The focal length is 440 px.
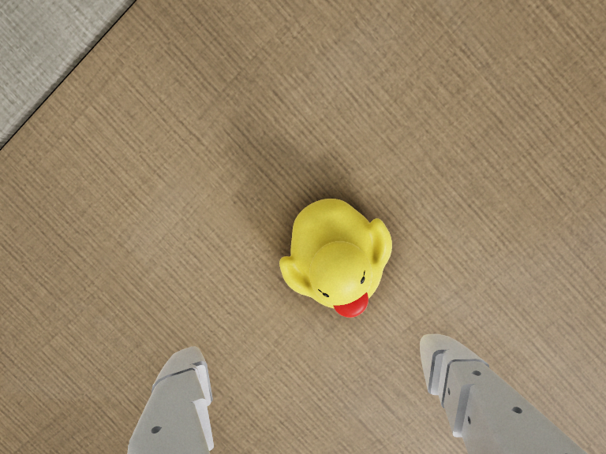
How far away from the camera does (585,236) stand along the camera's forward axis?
135 millimetres

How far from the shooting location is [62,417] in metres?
0.156

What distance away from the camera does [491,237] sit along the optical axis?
137mm

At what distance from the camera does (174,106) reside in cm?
13.7

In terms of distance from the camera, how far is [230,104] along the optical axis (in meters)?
0.136

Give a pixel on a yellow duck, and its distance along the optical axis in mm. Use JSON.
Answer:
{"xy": [342, 280], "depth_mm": 113}

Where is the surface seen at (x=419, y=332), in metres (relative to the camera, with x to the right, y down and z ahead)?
(0.038, 0.035, 0.143)

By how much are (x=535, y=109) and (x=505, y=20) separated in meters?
0.028

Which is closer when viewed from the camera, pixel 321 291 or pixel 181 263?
pixel 321 291

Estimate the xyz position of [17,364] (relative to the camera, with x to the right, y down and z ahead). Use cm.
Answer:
(-10.1, 4.9, 15.4)

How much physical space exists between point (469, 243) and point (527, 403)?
0.224 feet

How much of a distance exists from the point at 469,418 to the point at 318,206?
6.5 centimetres

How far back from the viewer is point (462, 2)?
0.418ft

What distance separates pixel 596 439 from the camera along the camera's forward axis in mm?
145

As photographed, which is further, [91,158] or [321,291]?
[91,158]

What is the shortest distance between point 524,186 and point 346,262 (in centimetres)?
6.4

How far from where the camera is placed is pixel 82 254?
0.480ft
